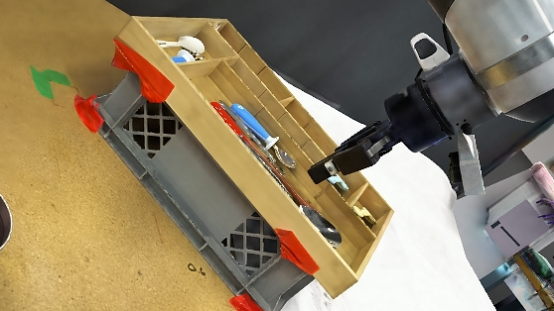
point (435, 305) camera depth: 128 cm
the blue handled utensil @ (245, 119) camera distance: 87 cm
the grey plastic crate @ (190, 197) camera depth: 81 cm
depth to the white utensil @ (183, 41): 91 cm
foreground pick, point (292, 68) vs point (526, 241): point (292, 68)
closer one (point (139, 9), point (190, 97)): point (190, 97)
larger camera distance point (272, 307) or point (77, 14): point (77, 14)
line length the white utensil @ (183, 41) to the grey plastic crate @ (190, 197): 25 cm
